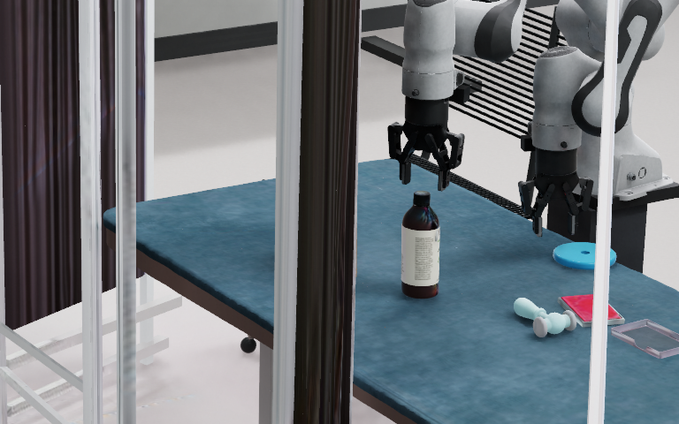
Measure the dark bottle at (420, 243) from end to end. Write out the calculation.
True size ≈ 16.9 cm
Endpoints: (419, 299), (421, 205)
Size in pixels = √((421 - 419)² + (299 - 205)²) = 94 px
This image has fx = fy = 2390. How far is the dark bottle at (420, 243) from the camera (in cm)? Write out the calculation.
Depth = focal length · true size / size in pixels = 2390 · 16.9 / 94 = 429.7 cm
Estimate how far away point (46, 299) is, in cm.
531.5
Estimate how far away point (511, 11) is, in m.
4.074
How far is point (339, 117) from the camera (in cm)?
359.1
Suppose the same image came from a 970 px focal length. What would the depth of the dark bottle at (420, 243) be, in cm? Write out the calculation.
Depth = focal length · true size / size in pixels = 970 · 16.9 / 94 = 174.4 cm
